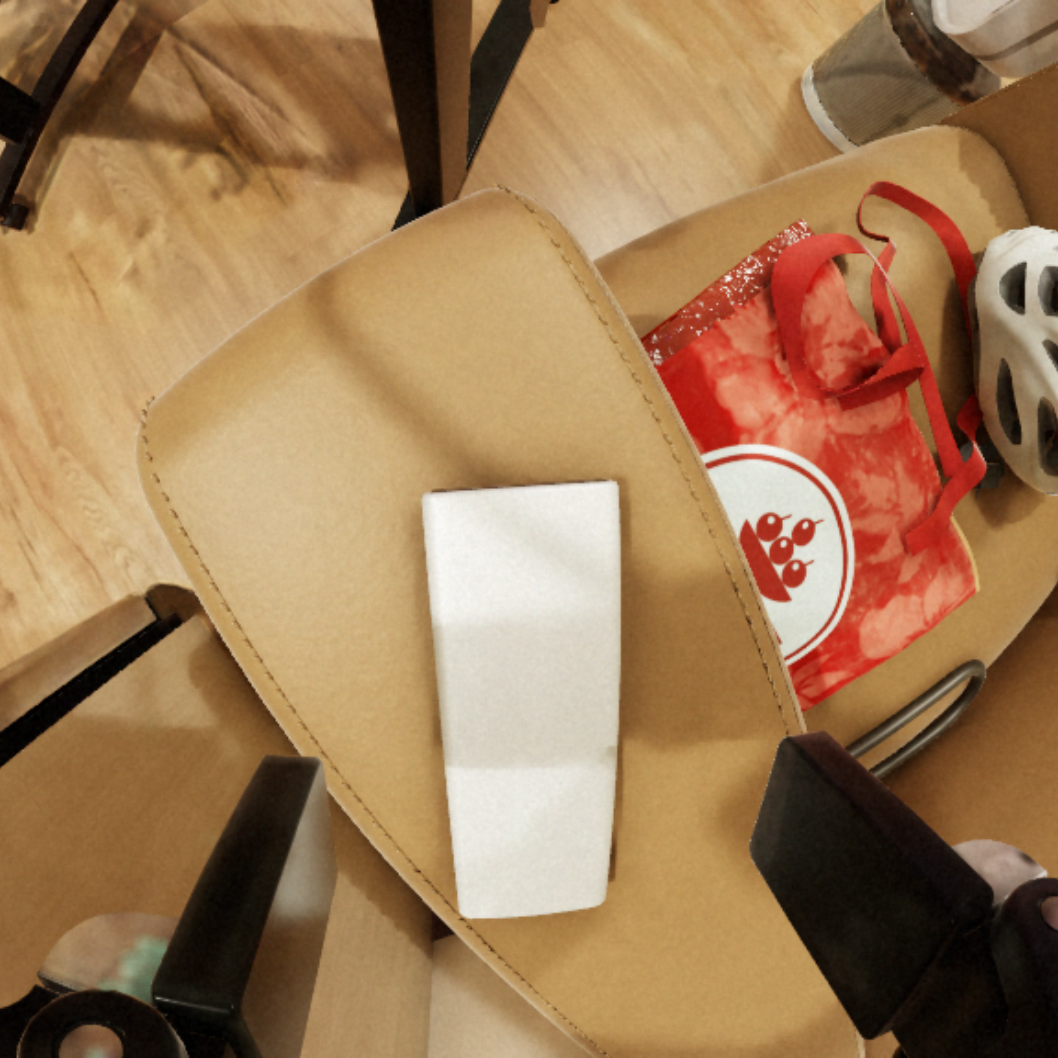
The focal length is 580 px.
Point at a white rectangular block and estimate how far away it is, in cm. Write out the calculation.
Pixel: (544, 693)
Edges: (439, 705), (618, 693)
Size in pixels = sqrt((618 - 439)^2 + (705 - 693)^2) = 179 px
Physical size: about 3.2 cm
Distance from the camera = focal length * physical size / size in pixels = 580 * 3.2 / 179 = 10.4 cm
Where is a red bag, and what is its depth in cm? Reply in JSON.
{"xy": [825, 454], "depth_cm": 29.1}
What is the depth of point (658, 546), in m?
0.10
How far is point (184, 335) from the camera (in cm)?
75.1
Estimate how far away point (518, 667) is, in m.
0.09
